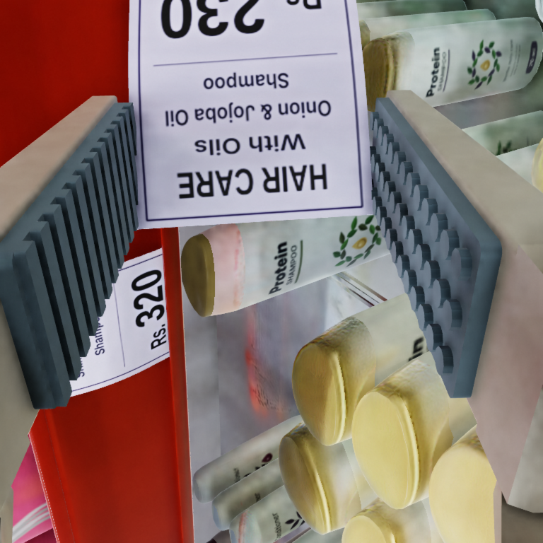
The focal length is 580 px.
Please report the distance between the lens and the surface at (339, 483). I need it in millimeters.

Around 308 mm.

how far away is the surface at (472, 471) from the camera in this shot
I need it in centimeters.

The surface at (472, 471) sits about 20.2 cm away.

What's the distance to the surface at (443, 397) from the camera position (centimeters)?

Close to 23.7 cm.

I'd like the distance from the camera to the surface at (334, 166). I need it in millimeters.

It's about 99 mm away.

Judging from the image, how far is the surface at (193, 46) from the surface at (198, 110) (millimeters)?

Somewhere around 12 mm.

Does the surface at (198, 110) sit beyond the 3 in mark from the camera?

Yes

